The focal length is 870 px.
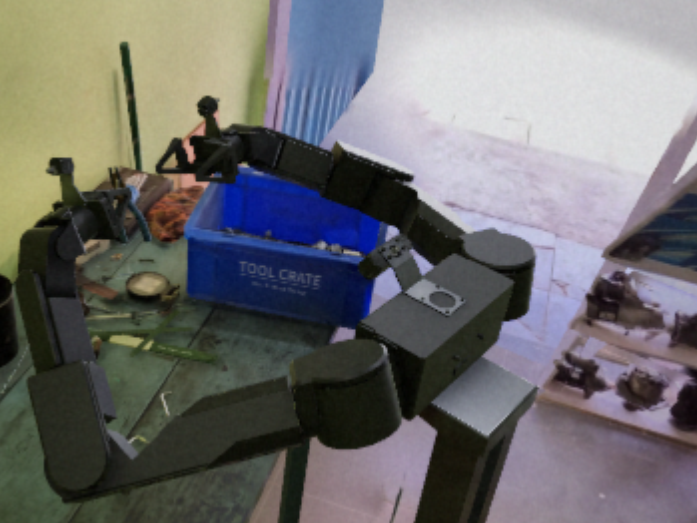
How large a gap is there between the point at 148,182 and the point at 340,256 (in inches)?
25.20

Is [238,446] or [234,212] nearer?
[238,446]

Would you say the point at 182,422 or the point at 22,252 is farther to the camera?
the point at 22,252

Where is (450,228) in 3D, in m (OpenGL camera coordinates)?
(0.176, 0.057, -1.525)

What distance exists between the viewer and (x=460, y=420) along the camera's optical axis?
4.123 feet

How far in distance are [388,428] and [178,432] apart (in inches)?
10.81

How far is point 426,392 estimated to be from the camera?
1242 millimetres

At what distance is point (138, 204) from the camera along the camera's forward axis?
2008 millimetres

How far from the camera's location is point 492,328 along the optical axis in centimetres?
136.4

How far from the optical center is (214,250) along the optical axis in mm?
1740

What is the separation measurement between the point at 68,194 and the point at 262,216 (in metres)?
0.77

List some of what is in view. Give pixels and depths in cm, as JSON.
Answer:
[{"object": "round dark-rimmed disc", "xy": [152, 294], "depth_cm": 177.4}]

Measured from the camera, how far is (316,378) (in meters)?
1.13

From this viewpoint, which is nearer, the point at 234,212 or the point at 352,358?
the point at 352,358

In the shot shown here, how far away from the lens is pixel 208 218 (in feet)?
6.10

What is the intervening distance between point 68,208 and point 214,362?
1.659 feet

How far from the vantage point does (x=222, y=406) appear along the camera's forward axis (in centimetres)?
114.2

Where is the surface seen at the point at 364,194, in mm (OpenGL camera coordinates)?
(30, 129, -1688)
